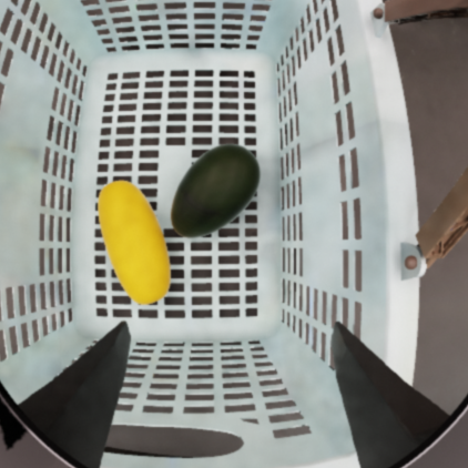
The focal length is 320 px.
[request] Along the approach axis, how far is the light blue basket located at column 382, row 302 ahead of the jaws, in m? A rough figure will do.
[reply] about 0.04 metres
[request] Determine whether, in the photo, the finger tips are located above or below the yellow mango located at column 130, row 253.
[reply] below
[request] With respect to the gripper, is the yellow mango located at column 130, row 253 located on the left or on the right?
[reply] left
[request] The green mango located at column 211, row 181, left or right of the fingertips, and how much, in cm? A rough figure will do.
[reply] 2 centimetres to the left
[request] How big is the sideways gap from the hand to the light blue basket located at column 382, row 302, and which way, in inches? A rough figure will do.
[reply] 3 inches to the right
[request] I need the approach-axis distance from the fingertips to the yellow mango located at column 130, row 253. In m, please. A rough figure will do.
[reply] about 0.14 metres
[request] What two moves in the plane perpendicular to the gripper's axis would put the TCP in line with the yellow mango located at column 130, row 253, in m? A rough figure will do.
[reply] 0.09 metres to the left, then 0.06 metres down
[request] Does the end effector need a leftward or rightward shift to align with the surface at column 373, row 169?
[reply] right
